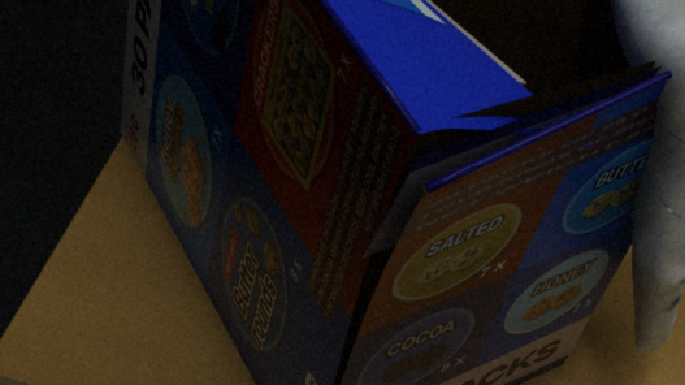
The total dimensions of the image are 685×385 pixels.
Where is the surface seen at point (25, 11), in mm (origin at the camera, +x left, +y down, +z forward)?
(470, -269, 1898)

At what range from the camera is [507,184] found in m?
0.467

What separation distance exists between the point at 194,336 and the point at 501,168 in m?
0.248

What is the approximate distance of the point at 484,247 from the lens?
507 mm

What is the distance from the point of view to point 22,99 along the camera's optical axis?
177.5 centimetres

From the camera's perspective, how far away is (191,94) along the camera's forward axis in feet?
2.006

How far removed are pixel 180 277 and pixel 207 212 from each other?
52 millimetres

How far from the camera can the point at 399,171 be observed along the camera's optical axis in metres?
0.451

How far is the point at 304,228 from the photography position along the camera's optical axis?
0.535 meters

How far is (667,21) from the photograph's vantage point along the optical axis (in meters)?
0.491

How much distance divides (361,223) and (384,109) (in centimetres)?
5.7

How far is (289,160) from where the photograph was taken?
53.2cm

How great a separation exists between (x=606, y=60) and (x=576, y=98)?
12.4cm

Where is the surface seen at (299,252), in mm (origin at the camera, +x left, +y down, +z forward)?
(18, 26, 545)

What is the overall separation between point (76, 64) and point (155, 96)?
122.5cm

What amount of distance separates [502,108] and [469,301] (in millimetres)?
116

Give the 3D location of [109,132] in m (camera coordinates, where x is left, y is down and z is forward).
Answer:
(0.322, -0.084, 1.763)

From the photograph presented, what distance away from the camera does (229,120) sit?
0.578m
